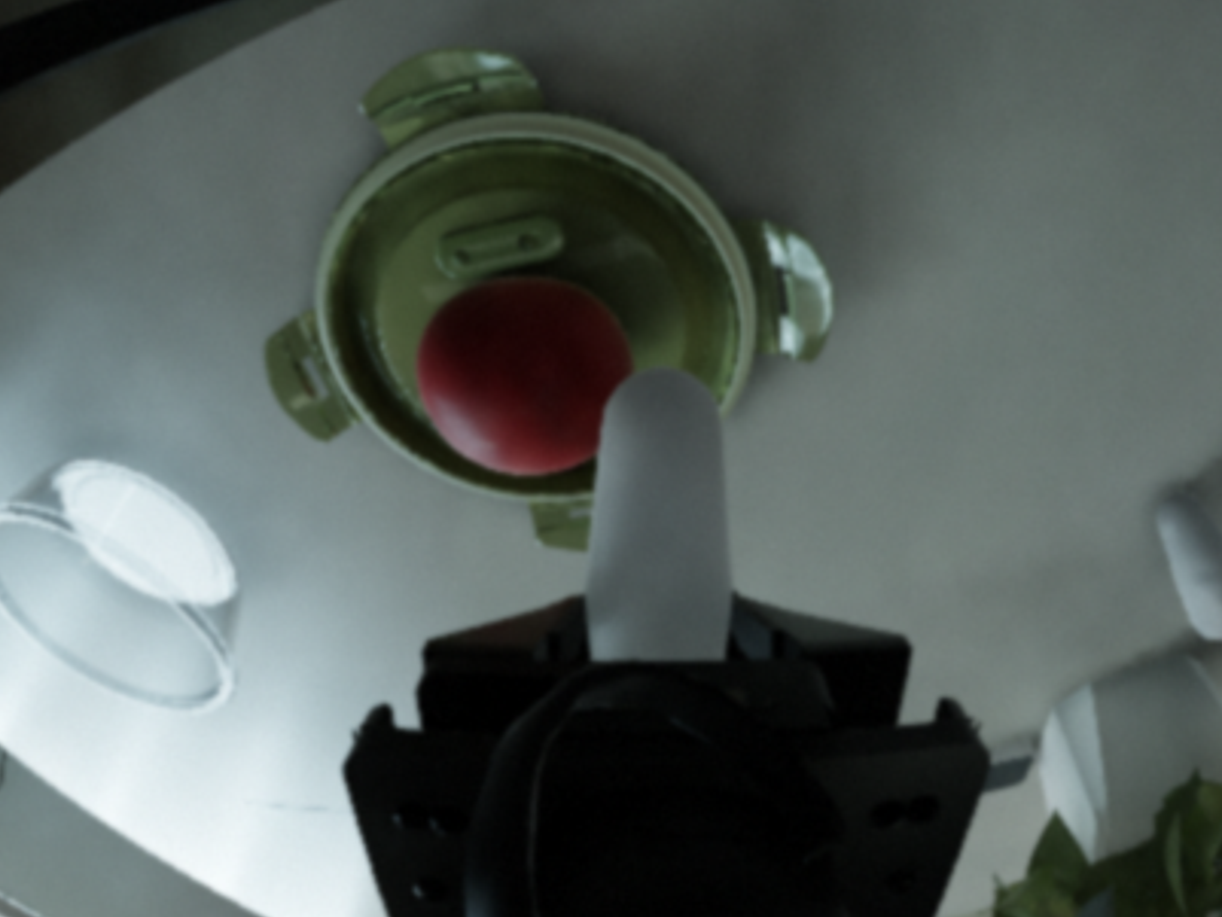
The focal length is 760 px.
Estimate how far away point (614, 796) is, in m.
0.10
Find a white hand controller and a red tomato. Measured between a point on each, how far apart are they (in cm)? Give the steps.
White hand controller: at (662, 498), depth ≈ 16.0 cm
Red tomato: at (489, 345), depth ≈ 21.5 cm
Gap in the image plane ≈ 6.1 cm
Depth gap = 21.5 - 16.0 = 5.5 cm
Distance = √(gap in the image plane² + depth gap²) = √(6.1² + 5.5²) = 8.2 cm
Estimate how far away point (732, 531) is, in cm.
34.1
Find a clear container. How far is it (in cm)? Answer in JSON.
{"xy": [138, 619], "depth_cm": 38.7}
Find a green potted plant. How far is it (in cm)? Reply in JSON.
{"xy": [1092, 888], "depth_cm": 31.3}
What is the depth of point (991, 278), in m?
0.26
